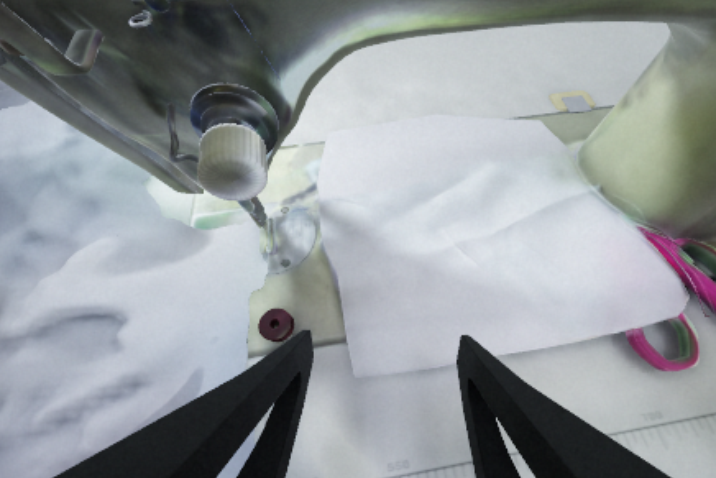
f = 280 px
<question>0.4 inches of clearance, enough for the dark red bobbin?
[A] No
[B] Yes</question>
<answer>[A] No</answer>
<question>I want to know how far the dark red bobbin is from the camera.
[A] 7.1 inches
[B] 11.2 inches</question>
<answer>[A] 7.1 inches</answer>
